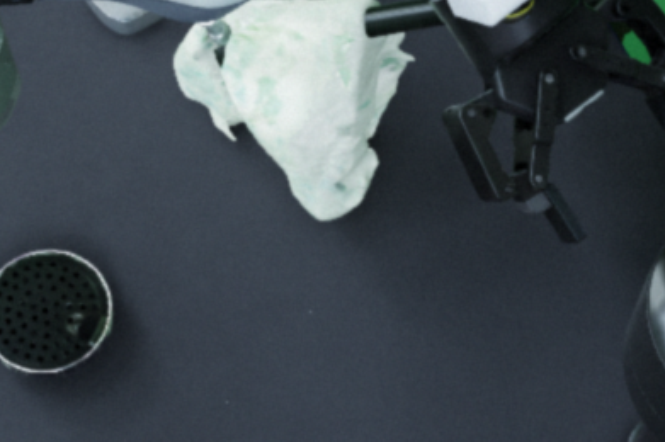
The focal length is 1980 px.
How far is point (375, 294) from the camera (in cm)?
141.0
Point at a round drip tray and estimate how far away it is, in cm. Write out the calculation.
Position in the image: (109, 323)
Edges: (45, 250), (45, 379)
Size in pixels = 379 - 250 = 129 px
True size ≈ 9.3 cm
Depth = focal length × true size / size in pixels = 1980 × 9.3 / 129 = 142.7 cm
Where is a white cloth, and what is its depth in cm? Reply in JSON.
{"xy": [310, 65], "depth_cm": 131.0}
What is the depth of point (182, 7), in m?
1.089
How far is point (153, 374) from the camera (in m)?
1.381
